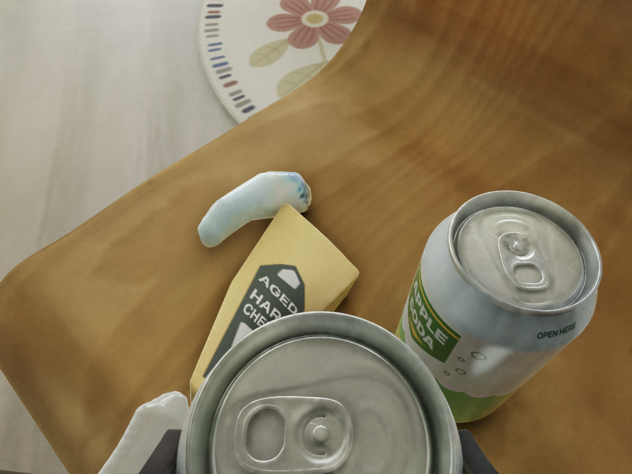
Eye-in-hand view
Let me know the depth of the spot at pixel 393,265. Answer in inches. About 12.1 in from the camera.
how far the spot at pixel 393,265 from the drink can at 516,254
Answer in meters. Approximately 0.137 m.
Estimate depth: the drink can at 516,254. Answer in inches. It's about 6.8 in away.
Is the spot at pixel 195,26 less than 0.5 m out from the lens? no
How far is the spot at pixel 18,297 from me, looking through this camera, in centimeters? Looks like 28.6 cm.
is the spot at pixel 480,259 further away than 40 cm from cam no
